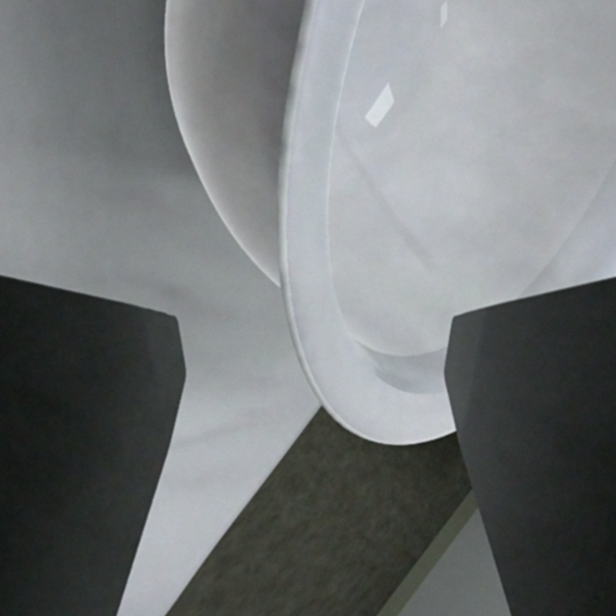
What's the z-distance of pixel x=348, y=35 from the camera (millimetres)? 103 millimetres
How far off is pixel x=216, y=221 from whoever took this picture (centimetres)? 27.3 centimetres
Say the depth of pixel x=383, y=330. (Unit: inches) 8.6 inches
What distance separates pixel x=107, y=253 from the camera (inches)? 9.6 inches
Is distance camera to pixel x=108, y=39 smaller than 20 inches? yes
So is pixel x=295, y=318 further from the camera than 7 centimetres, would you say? yes
